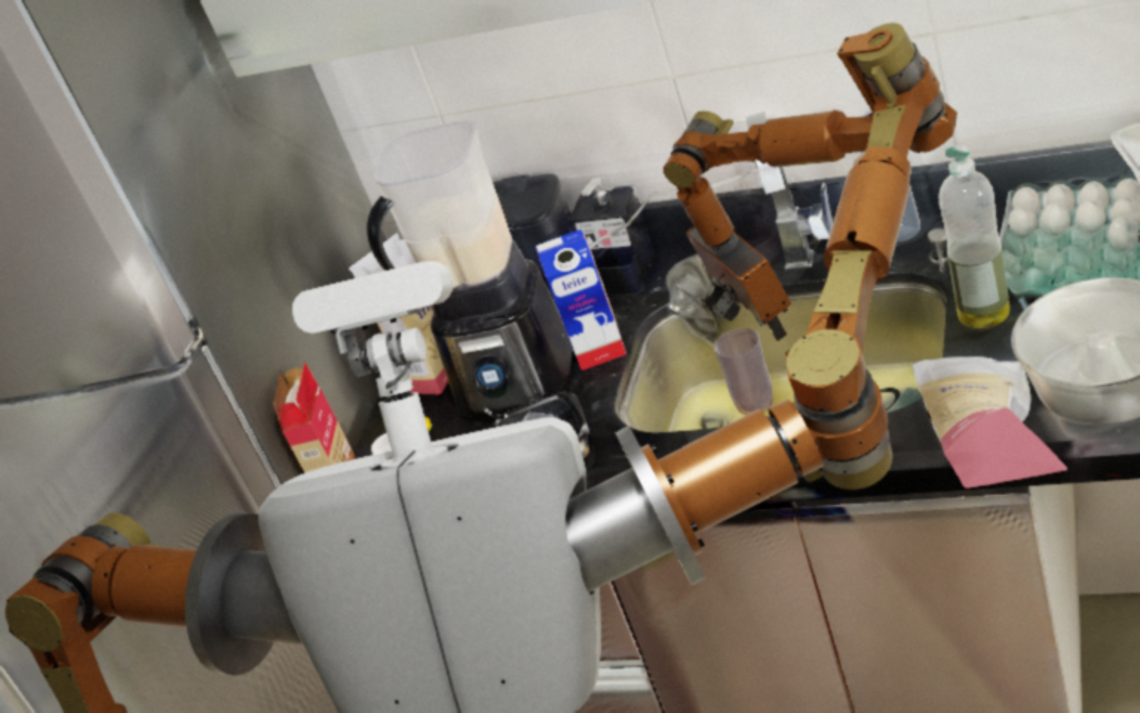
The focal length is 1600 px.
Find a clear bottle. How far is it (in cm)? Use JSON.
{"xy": [974, 296], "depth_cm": 216.6}
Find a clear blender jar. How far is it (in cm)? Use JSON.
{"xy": [428, 210], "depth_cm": 218.6}
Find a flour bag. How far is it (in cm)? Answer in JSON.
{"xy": [981, 440], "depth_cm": 192.6}
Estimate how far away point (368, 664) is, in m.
1.54
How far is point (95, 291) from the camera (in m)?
2.00
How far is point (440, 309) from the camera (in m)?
2.30
